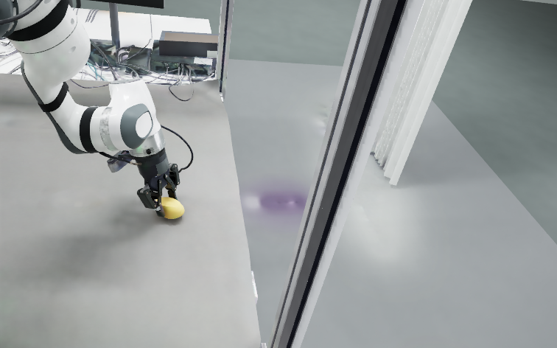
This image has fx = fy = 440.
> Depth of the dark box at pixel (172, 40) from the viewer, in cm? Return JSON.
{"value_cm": 175.1}
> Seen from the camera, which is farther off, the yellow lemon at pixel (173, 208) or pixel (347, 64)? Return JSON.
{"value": "yellow lemon at pixel (173, 208)"}
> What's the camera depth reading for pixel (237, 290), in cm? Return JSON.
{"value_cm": 102.7}
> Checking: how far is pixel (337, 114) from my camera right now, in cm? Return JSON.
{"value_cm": 45.5}
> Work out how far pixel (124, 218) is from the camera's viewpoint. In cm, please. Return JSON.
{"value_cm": 113.7}
